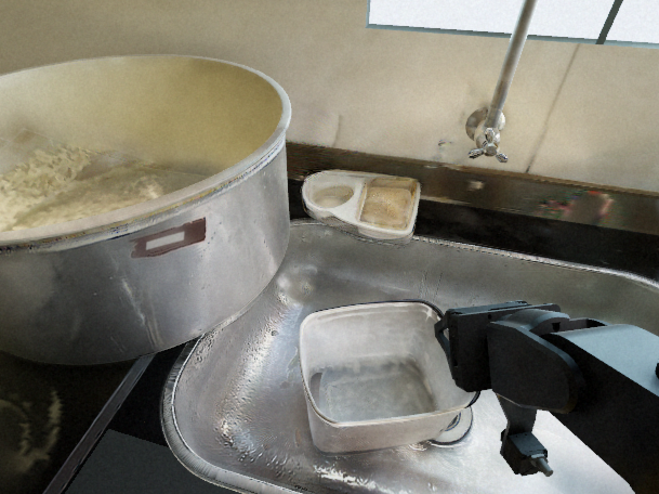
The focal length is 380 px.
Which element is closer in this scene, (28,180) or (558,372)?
(558,372)

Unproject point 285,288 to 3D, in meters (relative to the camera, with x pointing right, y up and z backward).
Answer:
(-0.071, -0.066, -0.597)

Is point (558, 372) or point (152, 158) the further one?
point (152, 158)

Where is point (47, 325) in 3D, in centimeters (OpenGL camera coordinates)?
(-22.7, -6.3, -29.9)

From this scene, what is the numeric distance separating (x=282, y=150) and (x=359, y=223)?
0.178 metres

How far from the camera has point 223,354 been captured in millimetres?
467

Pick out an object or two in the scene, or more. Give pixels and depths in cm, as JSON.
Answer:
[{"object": "white soap holder", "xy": [340, 189], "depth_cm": 60.3}, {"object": "white square container", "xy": [382, 375], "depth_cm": 51.7}, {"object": "tan soap bar", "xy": [383, 199], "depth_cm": 57.5}, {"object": "large metal pot", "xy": [153, 255], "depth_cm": 28.1}]

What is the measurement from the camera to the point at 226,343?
0.473 metres

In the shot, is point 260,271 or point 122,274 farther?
point 260,271

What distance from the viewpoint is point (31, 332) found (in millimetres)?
306

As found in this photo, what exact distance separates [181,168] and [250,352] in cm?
32.9

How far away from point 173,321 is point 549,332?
1.008ft

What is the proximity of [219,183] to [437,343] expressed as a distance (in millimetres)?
320

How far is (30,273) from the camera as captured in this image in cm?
25.7

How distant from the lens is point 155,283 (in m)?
0.299

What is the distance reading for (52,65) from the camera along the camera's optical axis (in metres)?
0.486

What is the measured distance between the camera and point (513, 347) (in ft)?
0.894

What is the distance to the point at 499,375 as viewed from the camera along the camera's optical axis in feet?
0.953
